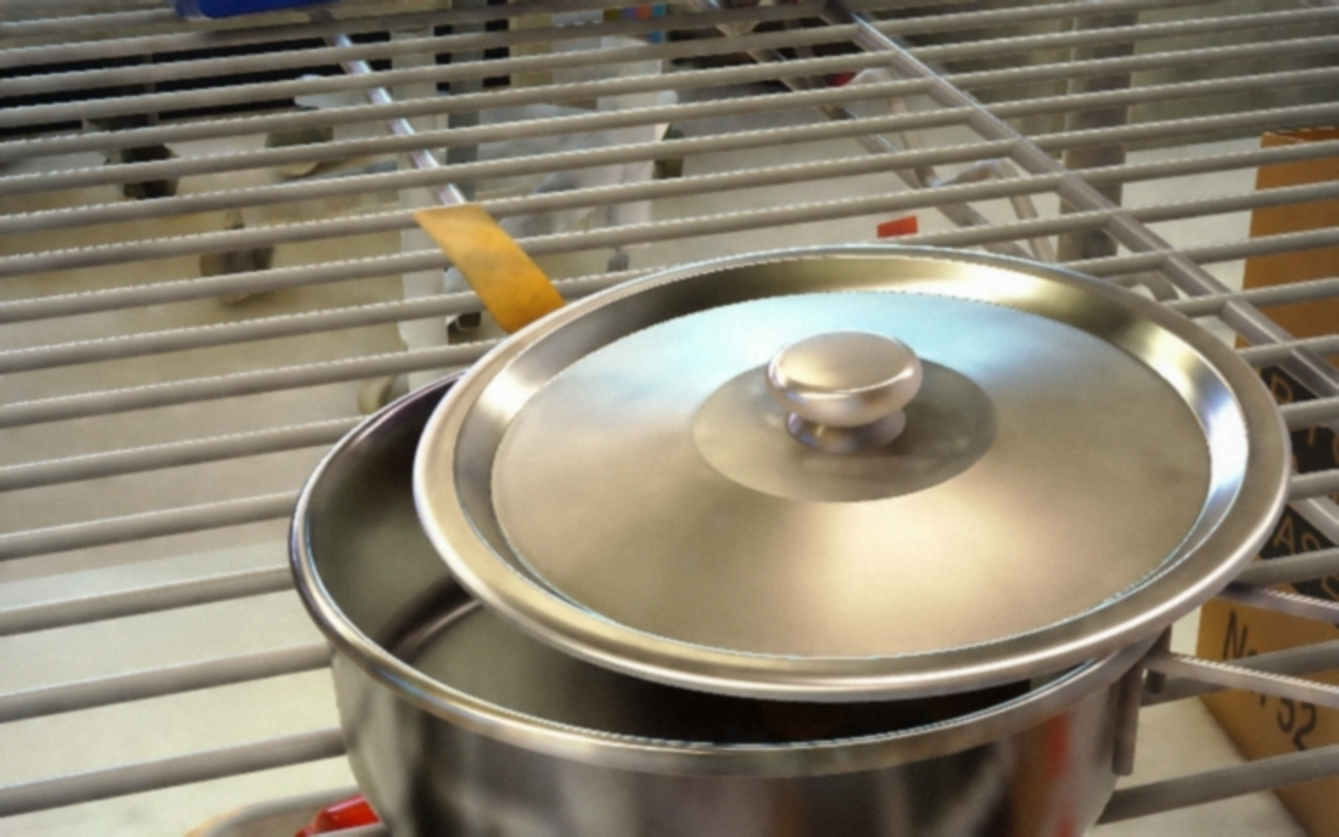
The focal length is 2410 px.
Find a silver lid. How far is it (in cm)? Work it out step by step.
Location: (604, 482)
Endpoints: (413, 474), (1291, 474)
Apparent size = 1291 - 413 = 878 px
Real size: about 9.7 cm
Distance = focal length * real size / apparent size = 2410 * 9.7 / 878 = 26.6 cm
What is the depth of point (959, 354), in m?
0.287
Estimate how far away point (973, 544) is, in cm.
25.3
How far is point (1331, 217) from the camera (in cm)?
136.6
